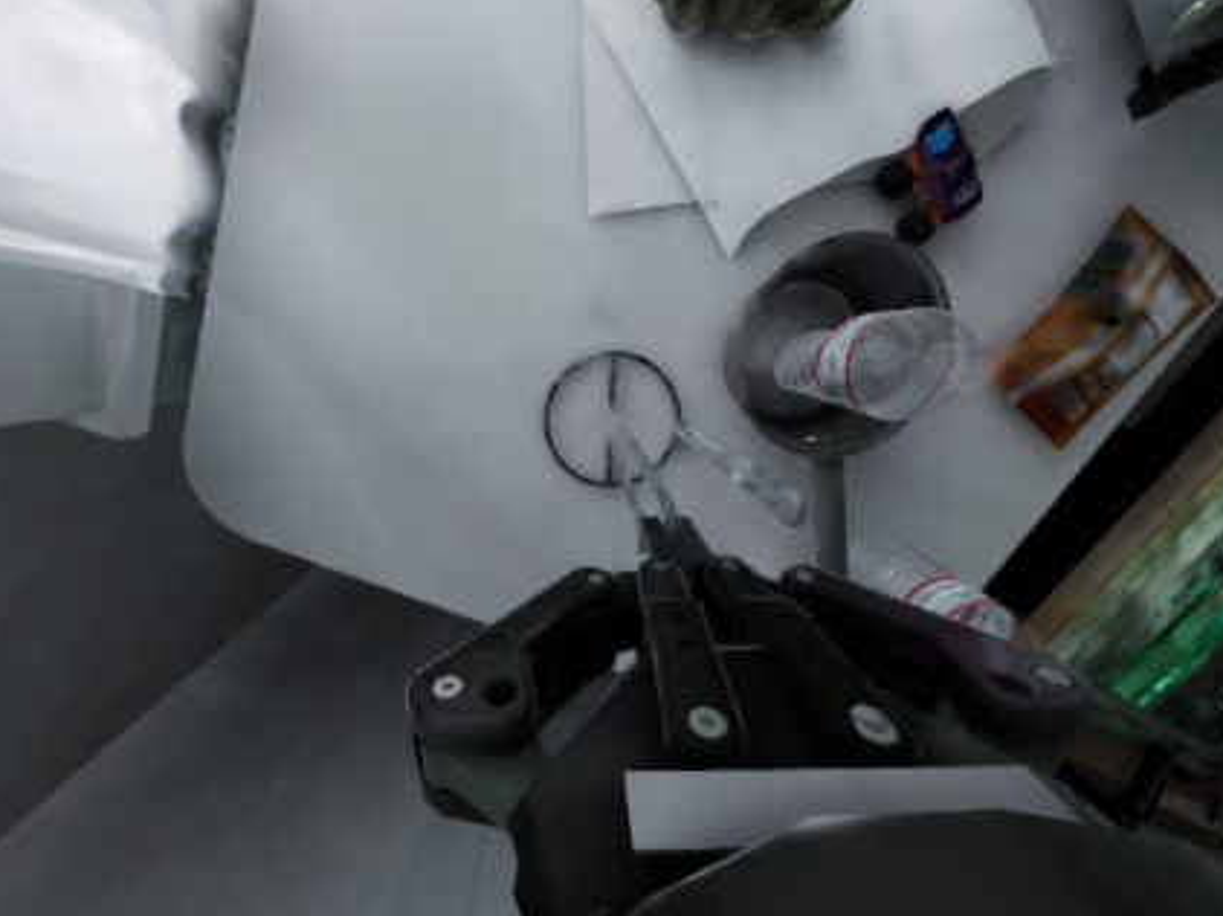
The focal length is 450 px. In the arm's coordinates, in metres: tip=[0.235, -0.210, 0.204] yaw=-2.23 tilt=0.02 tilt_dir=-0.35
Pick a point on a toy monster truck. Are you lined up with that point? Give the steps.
Toy monster truck: pixel (940, 131)
Going straight down, the gripper lands at: (611, 422)
Error right in the picture: about 0.221 m
Error up in the picture: about 0.208 m
Picture right, in the arm's axes = (cos(yaw), sin(yaw)) = (cos(-2.23), sin(-2.23)) = (-0.612, -0.790)
Picture up, in the arm's axes = (-sin(yaw), cos(yaw)) = (0.790, -0.612)
Move = error right * picture right + error up * picture up = 0.221 * (-0.612, -0.790) + 0.208 * (0.790, -0.612) = (0.029, -0.302) m
Goal = tip + move = (0.235, -0.210) + (0.029, -0.302) = (0.264, -0.512) m
Length of the move = sqrt(0.029^2 + (-0.302)^2) = 0.303 m
Lined up (within 0.02 m)? 0.303 >= 0.02, so no
